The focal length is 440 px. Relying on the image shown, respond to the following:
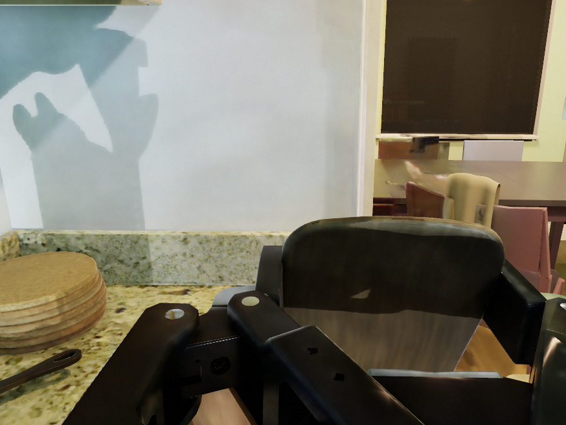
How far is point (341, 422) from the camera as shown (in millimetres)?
73

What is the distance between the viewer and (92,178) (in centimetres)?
78.5

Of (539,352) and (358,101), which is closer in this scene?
(539,352)

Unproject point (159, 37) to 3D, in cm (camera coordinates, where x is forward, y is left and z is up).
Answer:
(70.0, 19.5, 28.0)

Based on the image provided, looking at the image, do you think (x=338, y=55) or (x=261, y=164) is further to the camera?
(x=261, y=164)

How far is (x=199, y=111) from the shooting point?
733 millimetres

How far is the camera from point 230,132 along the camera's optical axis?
29.11 inches

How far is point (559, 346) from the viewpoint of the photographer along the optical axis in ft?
0.296

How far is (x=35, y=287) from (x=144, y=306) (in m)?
0.163

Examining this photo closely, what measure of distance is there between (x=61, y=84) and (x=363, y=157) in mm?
525

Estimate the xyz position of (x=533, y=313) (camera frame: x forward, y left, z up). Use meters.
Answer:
(0.121, -0.071, -0.029)

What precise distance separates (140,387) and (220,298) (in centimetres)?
4.3

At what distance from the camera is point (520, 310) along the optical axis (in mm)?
125

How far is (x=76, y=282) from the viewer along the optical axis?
666 millimetres

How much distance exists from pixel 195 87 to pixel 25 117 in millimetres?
294

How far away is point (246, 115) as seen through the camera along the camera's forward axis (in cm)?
72.8

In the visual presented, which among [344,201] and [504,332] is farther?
[344,201]
